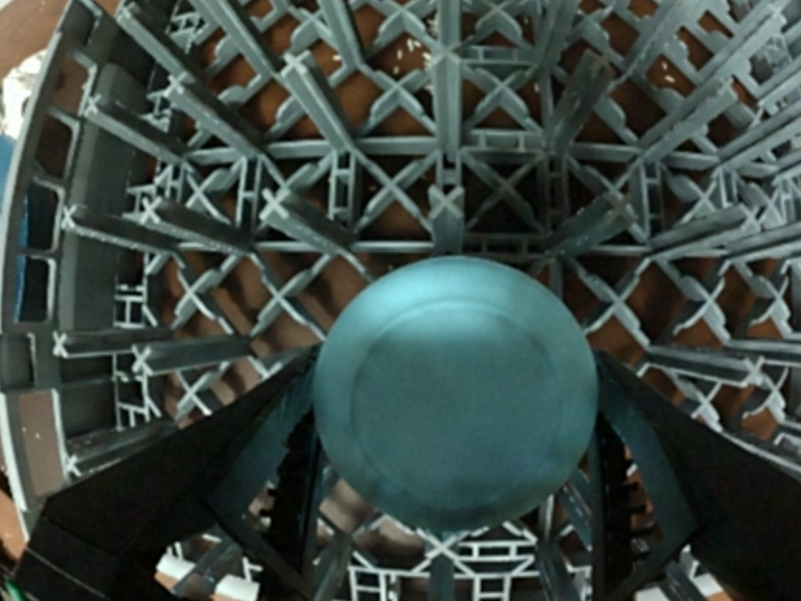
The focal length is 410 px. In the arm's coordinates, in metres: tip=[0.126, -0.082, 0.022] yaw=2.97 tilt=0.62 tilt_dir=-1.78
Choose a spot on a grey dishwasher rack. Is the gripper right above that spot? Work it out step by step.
Grey dishwasher rack: pixel (124, 112)
Going straight down, the gripper lands at: (453, 339)
Offset right in the picture ≈ -0.157 m
Offset up in the picture ≈ 0.102 m
Picture right, in the arm's axes = (cos(yaw), sin(yaw)) = (cos(2.97), sin(2.97)) = (-0.985, 0.171)
Picture up, in the arm's axes = (-sin(yaw), cos(yaw)) = (-0.171, -0.985)
Move = offset right × picture right + offset up × picture up = -0.157 × (-0.985, 0.171) + 0.102 × (-0.171, -0.985) = (0.137, -0.127) m
Goal = tip + move = (0.126, -0.082) + (0.137, -0.127) = (0.263, -0.209) m
Distance to move = √(0.137² + (-0.127)²) = 0.187 m
Lined up (within 0.02 m)? 0.187 ≥ 0.02, so no
